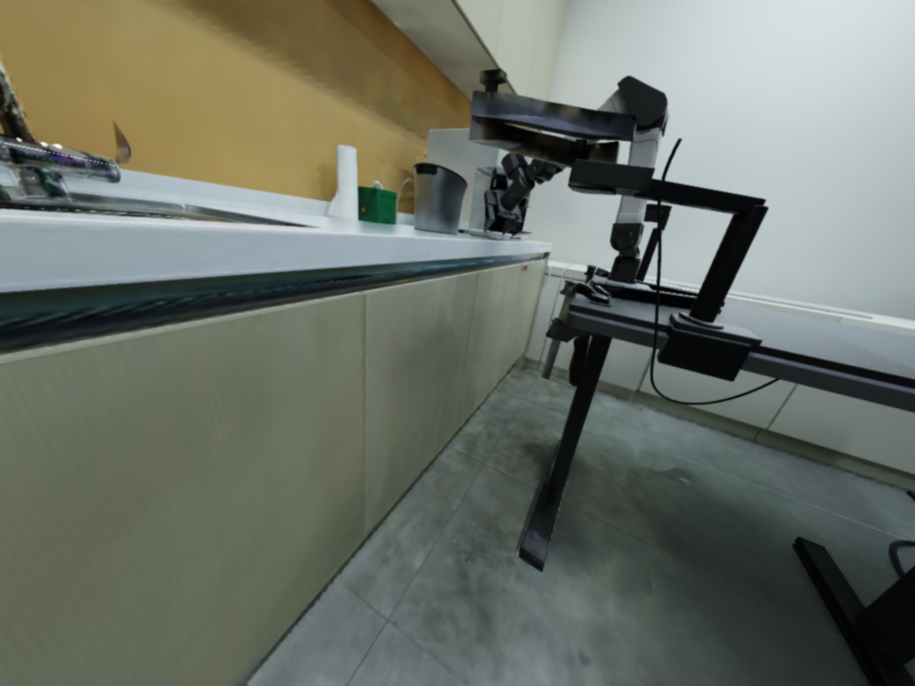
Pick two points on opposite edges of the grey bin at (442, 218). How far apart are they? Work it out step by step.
True size: about 14.7 cm
Edges: (414, 197), (461, 203)
Apparent size = sqrt((461 - 414)^2 + (203 - 197)^2) = 47 px
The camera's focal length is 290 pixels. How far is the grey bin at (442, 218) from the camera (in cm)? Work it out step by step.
Distance from the camera = focal length * true size / apparent size = 290 * 14.7 / 47 = 90.7 cm
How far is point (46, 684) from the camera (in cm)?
26.5
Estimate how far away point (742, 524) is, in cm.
105.9
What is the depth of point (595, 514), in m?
1.021
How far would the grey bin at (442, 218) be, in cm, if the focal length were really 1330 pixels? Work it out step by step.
Distance from the camera = focal length * true size / apparent size = 1330 * 14.7 / 47 = 416.0 cm
